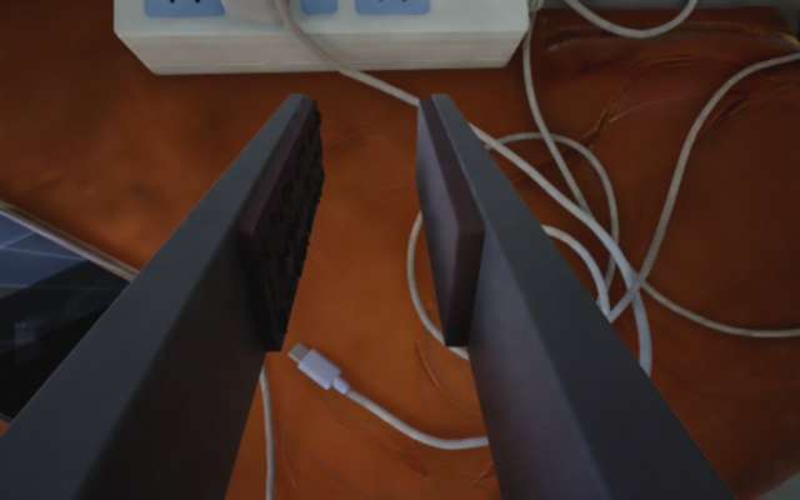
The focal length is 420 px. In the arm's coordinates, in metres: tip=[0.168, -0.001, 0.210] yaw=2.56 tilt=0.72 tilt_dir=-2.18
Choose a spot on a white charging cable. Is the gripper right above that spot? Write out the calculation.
White charging cable: pixel (666, 215)
Where the gripper would land: (369, 227)
Offset right in the picture: about 0.134 m
Offset up in the picture: about 0.001 m
Picture right, in the arm's axes = (cos(yaw), sin(yaw)) = (cos(2.56), sin(2.56)) = (-0.836, 0.549)
Picture up, in the arm's axes = (-sin(yaw), cos(yaw)) = (-0.549, -0.836)
Move = offset right * picture right + offset up * picture up = 0.134 * (-0.836, 0.549) + 0.001 * (-0.549, -0.836) = (-0.113, 0.073) m
New position = tip + move = (0.168, -0.001) + (-0.113, 0.073) = (0.055, 0.072) m
Distance to move = sqrt((-0.113)^2 + 0.073^2) = 0.135 m
Lined up (within 0.02 m)? 0.135 >= 0.02, so no
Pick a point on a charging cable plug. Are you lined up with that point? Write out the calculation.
Charging cable plug: pixel (326, 371)
Where the gripper would land: (369, 227)
Offset right in the picture: about -0.020 m
Offset up in the picture: about -0.068 m
Picture right, in the arm's axes = (cos(yaw), sin(yaw)) = (cos(2.56), sin(2.56)) = (-0.836, 0.549)
Picture up, in the arm's axes = (-sin(yaw), cos(yaw)) = (-0.549, -0.836)
Move = offset right * picture right + offset up * picture up = -0.020 * (-0.836, 0.549) + (-0.068) * (-0.549, -0.836) = (0.054, 0.046) m
New position = tip + move = (0.168, -0.001) + (0.054, 0.046) = (0.222, 0.045) m
Distance to move = sqrt(0.054^2 + 0.046^2) = 0.071 m
Lined up (within 0.02 m)? 0.071 >= 0.02, so no
